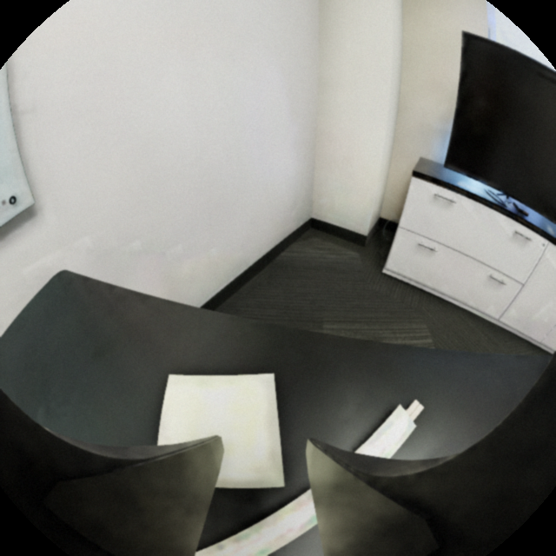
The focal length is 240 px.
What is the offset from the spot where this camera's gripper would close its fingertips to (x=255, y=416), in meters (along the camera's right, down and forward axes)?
(-0.008, 0.011, 0.042)

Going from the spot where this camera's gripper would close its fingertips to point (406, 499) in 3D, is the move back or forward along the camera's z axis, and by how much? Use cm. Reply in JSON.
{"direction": "back", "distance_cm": 7.1}

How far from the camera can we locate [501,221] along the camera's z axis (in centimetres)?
85.2

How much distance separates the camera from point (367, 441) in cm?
11.7

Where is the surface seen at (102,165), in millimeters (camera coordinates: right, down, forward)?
(-524, -337, 527)

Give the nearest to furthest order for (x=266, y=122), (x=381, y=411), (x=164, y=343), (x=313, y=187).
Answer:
(x=381, y=411) < (x=164, y=343) < (x=266, y=122) < (x=313, y=187)

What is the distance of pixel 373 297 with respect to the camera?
136.4 centimetres

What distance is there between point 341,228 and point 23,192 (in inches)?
73.38

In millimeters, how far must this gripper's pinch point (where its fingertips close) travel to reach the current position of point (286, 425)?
52

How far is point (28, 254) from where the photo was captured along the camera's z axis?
16.18 inches

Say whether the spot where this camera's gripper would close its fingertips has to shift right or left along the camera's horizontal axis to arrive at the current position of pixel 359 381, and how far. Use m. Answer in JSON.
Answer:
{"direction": "right", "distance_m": 0.066}

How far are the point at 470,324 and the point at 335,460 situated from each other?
165.6 cm

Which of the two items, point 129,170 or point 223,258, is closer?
point 129,170

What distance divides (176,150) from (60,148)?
0.421 meters

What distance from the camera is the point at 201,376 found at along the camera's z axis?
0.504 feet

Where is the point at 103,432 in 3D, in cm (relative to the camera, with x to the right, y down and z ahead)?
(-12.9, 11.4, 11.7)

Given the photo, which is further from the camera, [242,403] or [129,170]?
[129,170]

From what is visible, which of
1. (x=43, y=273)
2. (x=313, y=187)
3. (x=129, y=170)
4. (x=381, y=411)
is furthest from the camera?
(x=313, y=187)

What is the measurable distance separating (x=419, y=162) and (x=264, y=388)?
1.674m

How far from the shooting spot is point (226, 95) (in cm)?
76.4

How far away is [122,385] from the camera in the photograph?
0.150 metres

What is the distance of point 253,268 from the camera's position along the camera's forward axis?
1465 mm

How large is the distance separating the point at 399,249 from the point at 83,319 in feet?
5.037

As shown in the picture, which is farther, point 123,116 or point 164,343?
point 123,116

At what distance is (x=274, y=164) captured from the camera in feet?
4.029

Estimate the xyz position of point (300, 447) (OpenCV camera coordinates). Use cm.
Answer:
(1.4, 10.7, 12.4)

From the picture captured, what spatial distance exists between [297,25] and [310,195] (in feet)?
4.032
